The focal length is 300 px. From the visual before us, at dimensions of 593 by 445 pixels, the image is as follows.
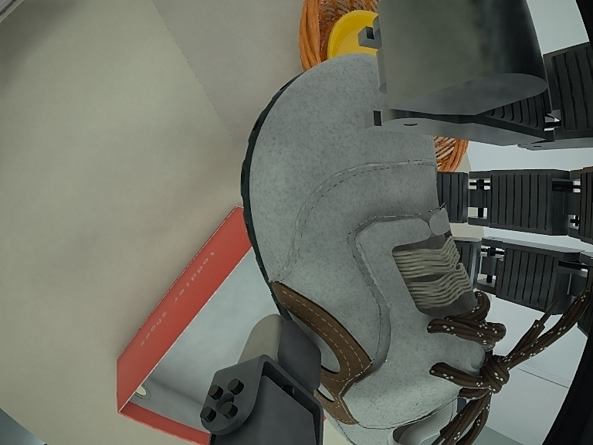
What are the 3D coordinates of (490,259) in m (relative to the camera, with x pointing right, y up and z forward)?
(0.088, -0.017, 0.118)

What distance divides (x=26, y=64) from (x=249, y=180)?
0.892 ft

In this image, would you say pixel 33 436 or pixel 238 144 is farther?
pixel 33 436

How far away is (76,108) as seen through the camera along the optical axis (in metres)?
0.20

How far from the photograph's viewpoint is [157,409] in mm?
224

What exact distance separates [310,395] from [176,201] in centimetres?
23.1

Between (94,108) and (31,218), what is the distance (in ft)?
0.37

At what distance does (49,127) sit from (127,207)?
0.11m

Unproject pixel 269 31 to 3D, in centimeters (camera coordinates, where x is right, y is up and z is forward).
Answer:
(-3.0, 21.1, 28.8)

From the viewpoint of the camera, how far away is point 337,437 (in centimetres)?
44.3

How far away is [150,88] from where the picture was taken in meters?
0.24

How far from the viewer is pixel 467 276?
0.09m

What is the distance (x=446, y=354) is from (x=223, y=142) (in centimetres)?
26.4

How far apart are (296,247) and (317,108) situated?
41mm

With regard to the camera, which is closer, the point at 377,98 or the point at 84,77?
the point at 377,98

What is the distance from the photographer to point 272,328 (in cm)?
9.1

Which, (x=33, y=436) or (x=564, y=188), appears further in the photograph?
(x=33, y=436)

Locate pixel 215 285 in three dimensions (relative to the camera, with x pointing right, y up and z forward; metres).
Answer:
(-0.060, -0.047, 0.216)

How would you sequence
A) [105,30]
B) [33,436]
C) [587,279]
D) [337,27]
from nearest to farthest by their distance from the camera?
1. [587,279]
2. [105,30]
3. [337,27]
4. [33,436]

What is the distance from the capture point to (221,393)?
0.220ft

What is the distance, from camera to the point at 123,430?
25.4 centimetres

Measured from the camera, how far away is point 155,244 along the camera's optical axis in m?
0.26

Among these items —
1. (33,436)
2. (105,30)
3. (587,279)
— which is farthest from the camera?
(33,436)
